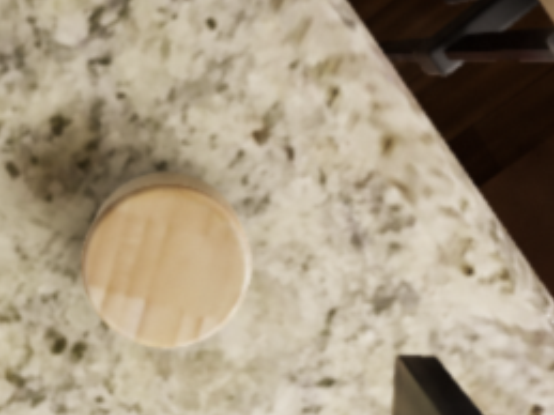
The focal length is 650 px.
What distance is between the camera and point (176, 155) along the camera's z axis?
200 mm

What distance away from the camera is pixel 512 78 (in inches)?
46.67

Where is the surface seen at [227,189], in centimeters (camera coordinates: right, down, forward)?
(-1.7, -0.6, 20.5)

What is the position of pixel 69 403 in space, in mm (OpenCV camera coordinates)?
(-71, 65, 212)

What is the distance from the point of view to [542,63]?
1188mm

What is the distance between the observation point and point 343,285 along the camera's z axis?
0.719 ft

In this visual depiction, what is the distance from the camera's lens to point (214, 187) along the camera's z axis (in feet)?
0.671

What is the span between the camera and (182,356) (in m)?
0.215

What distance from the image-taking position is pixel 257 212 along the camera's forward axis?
20.9 centimetres

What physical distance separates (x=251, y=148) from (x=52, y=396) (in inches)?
4.16

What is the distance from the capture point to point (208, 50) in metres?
0.195

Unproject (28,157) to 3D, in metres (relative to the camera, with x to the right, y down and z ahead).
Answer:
(-0.078, -0.016, 0.192)

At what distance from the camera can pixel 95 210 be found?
0.200 metres
